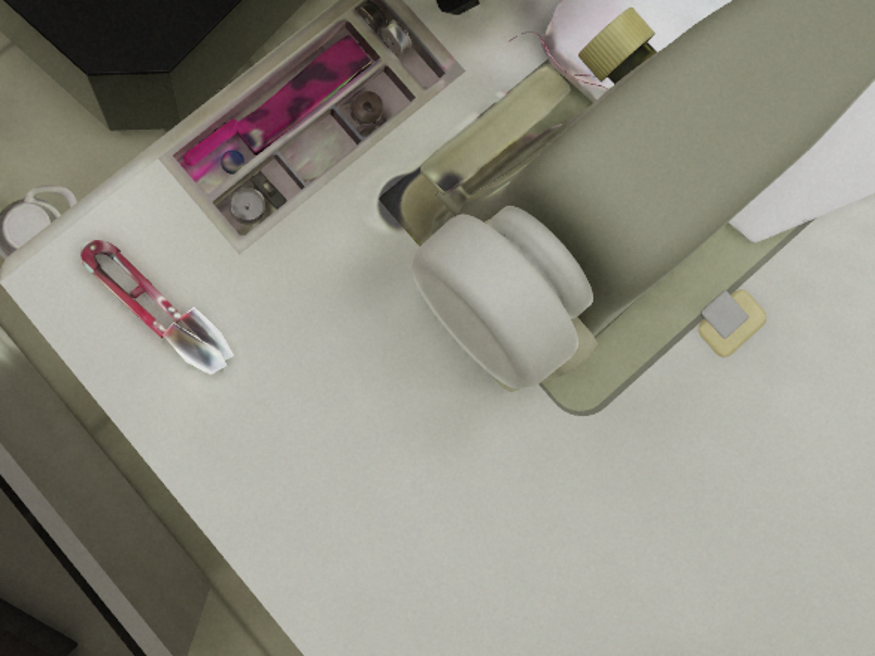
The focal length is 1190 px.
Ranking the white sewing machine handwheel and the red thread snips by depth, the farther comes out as the red thread snips.
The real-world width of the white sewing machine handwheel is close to 0.082 meters.
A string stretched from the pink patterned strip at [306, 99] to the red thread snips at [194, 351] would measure 0.174 meters.
